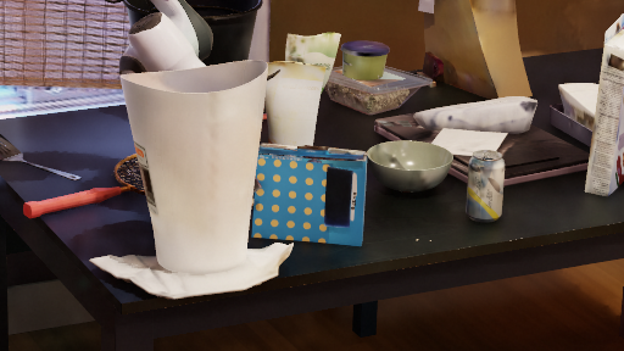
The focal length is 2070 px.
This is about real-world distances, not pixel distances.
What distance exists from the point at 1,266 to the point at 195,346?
86.2cm

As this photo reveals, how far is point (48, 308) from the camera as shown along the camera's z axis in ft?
16.59

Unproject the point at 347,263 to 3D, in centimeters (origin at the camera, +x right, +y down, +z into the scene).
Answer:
(6.2, 15.3, 358.1)

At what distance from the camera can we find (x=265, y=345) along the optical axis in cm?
502.8

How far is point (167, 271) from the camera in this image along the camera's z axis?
348.7 cm

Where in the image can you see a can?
(483,196)

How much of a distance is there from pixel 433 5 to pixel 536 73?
0.32m

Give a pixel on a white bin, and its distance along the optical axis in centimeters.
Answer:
(185, 155), 339.3 centimeters

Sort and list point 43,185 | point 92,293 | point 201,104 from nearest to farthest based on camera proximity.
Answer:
point 201,104
point 92,293
point 43,185

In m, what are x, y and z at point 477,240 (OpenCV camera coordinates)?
(0.295, 0.116, 3.699)

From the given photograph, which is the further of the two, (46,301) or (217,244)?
(46,301)

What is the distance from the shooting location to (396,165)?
13.081 feet

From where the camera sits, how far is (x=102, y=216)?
12.312 feet

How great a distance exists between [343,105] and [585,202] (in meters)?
0.70

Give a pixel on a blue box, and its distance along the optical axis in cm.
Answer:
[307, 210], 365.2 cm

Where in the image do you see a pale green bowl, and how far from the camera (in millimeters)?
(386, 159), 3983 millimeters

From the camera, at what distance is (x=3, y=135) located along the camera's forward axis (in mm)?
4142

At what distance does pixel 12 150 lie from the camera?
159.00 inches

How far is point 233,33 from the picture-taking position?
13.309 ft

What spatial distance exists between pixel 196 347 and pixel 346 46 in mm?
1007

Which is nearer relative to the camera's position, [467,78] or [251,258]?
[251,258]
